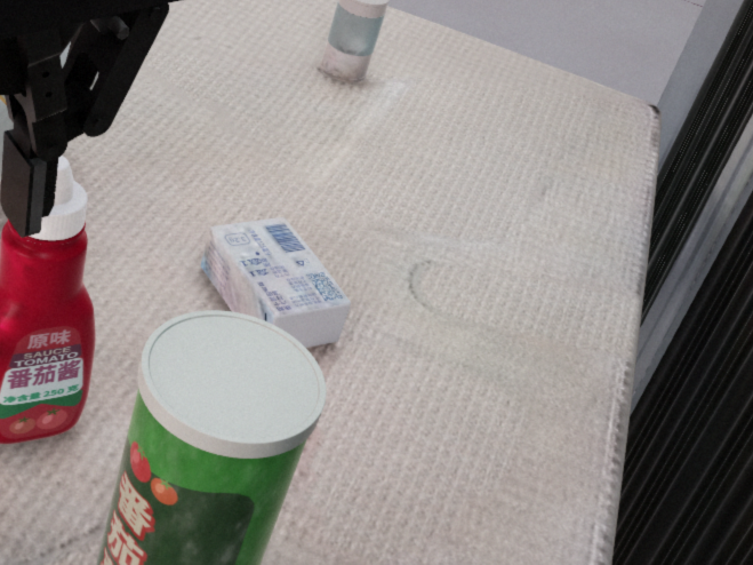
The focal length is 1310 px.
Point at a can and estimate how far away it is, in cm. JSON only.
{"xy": [354, 18], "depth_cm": 108.2}
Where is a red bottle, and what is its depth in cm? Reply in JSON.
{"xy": [27, 390], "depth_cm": 68.0}
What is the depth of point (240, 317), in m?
0.50
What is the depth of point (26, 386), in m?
0.68
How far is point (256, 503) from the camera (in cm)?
47.8
